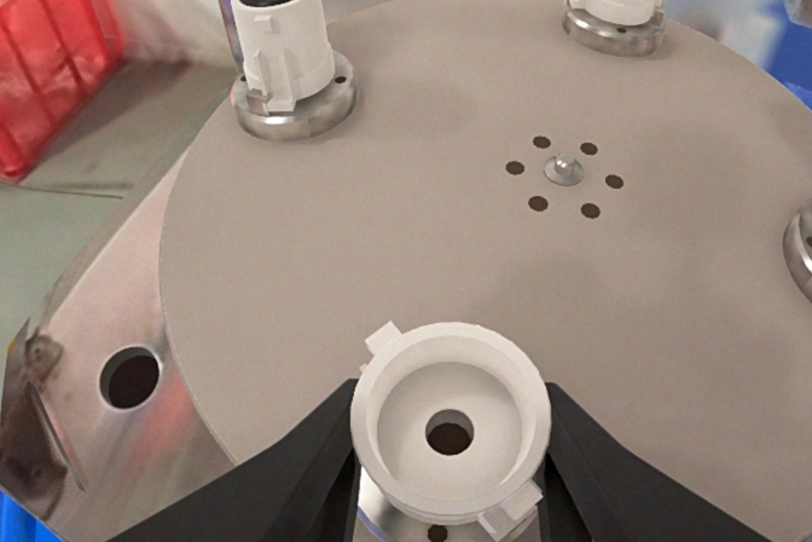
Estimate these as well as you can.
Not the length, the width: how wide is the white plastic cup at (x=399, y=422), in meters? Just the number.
0.034
